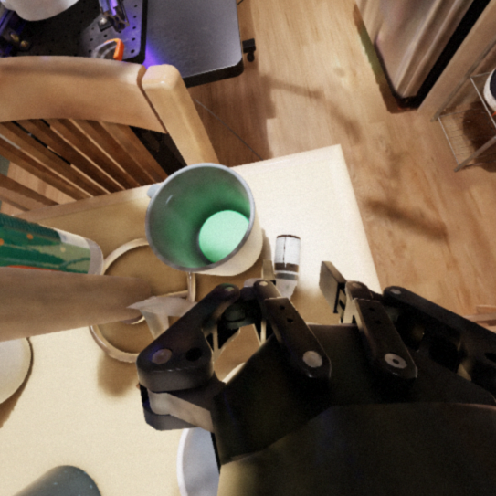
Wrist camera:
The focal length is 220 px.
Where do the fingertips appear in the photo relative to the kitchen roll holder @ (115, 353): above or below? above
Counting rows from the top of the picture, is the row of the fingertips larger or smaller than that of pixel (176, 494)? smaller
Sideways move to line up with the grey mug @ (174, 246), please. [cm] left: 10.4
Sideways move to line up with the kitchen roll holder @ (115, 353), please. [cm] left: 18.0
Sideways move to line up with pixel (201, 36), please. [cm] left: 11.6
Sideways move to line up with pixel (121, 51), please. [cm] left: 23.5
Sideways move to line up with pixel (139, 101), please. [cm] left: 14.4
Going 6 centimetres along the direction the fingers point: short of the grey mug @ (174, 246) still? no
